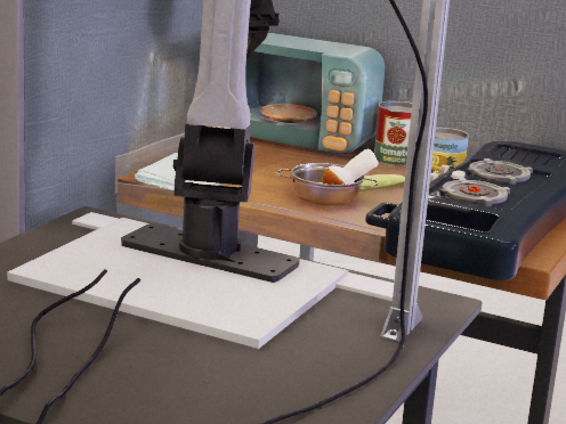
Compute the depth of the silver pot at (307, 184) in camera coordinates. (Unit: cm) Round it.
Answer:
151
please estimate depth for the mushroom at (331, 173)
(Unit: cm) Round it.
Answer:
151
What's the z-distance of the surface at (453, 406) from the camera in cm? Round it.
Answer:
246
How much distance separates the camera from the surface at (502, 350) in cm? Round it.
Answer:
275
